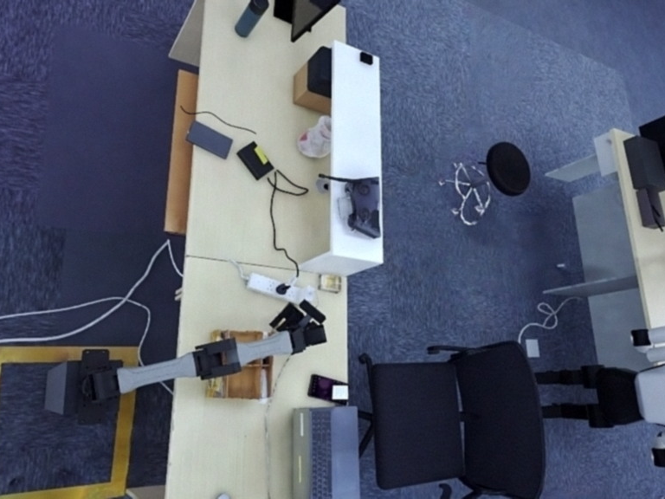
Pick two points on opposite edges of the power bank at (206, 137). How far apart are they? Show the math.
Physical span ≈ 14.6 cm
Endpoints: (189, 129), (229, 149)
Apparent span = √((229 − 189)² + (149 − 129)²) = 45 px
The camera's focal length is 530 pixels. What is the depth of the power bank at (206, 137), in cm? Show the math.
Depth = focal length × physical span / apparent span = 530 × 14.6 / 45 = 172.0 cm
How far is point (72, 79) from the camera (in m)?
2.350
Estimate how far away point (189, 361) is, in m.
1.372
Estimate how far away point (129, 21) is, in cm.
255.6
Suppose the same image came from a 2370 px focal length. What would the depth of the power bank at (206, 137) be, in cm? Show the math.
Depth = focal length × physical span / apparent span = 2370 × 14.6 / 45 = 768.9 cm
